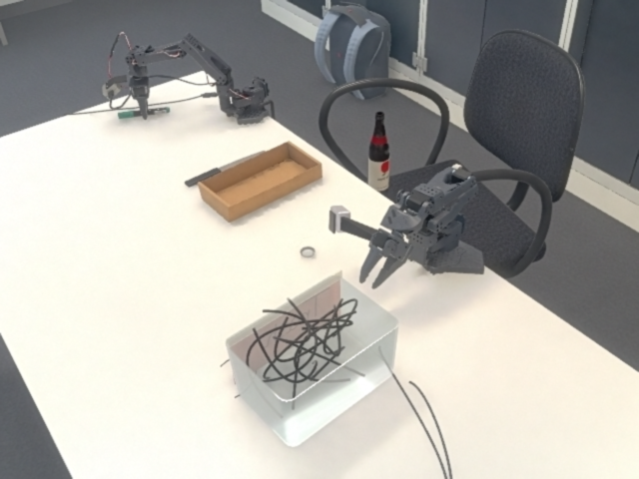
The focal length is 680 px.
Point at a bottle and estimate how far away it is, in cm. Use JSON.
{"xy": [379, 138], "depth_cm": 179.9}
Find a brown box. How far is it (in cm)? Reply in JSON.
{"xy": [293, 169], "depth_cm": 158.0}
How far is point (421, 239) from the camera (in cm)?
122.5
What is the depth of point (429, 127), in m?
3.168
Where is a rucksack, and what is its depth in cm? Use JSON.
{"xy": [352, 27], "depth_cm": 319.9}
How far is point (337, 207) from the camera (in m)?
1.255
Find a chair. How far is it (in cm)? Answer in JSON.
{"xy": [537, 134], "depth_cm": 172.0}
